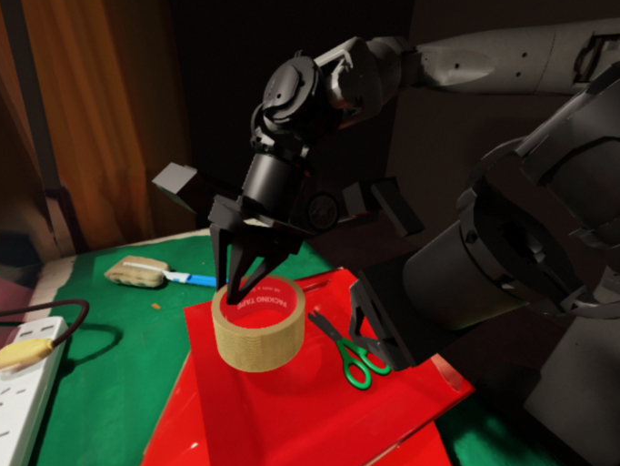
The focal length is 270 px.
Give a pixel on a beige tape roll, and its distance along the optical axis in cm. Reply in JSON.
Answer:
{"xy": [275, 341], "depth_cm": 24.0}

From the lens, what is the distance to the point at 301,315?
0.845 ft

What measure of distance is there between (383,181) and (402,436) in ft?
0.71

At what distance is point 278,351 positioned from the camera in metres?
0.25

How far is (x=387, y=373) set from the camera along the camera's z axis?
0.29 meters

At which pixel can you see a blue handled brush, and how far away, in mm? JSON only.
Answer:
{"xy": [131, 272], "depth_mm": 426}

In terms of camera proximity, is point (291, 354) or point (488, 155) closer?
point (488, 155)

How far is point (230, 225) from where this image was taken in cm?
26.6

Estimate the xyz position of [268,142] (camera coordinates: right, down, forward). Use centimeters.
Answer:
(-3.9, -8.2, 24.9)

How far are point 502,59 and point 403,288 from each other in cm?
56.6

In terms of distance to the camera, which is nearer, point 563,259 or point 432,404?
point 563,259

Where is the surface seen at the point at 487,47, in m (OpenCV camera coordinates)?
(0.331, -0.346, 0.520)

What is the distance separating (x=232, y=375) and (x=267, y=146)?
0.768 feet

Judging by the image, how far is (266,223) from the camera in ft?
0.78

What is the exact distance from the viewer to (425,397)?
0.870 feet

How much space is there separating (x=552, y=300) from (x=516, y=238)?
0.04m

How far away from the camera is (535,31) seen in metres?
0.50

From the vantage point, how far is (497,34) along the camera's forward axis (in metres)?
0.52

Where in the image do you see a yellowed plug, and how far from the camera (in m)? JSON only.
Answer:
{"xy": [3, 363], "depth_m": 0.262}

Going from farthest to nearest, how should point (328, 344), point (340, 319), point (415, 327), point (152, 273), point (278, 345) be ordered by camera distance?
1. point (152, 273)
2. point (340, 319)
3. point (328, 344)
4. point (278, 345)
5. point (415, 327)

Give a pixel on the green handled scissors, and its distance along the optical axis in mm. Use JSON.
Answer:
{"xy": [358, 351], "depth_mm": 308}
